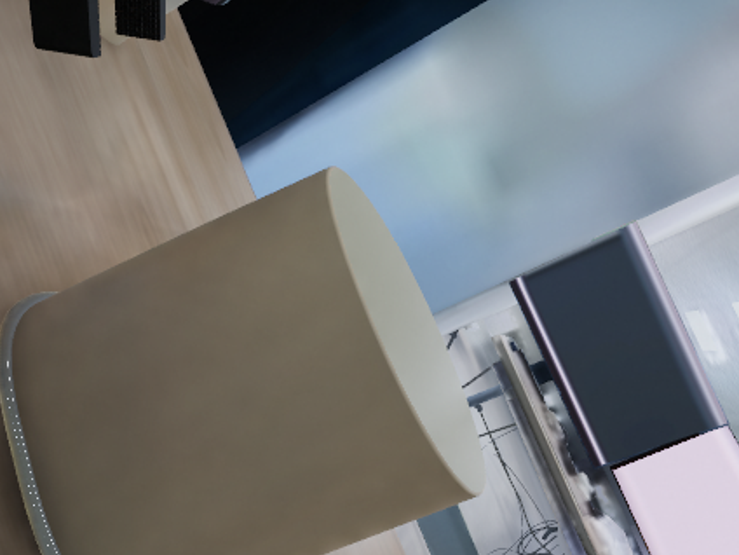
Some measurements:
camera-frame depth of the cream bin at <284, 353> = 17.7 centimetres.
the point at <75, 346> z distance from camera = 20.0 centimetres.
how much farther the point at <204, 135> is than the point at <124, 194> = 17.2 centimetres.
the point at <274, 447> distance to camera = 17.5 centimetres.
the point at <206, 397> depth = 18.1 centimetres.
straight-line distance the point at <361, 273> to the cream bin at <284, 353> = 3.4 centimetres.
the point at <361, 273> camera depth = 18.8 centimetres.
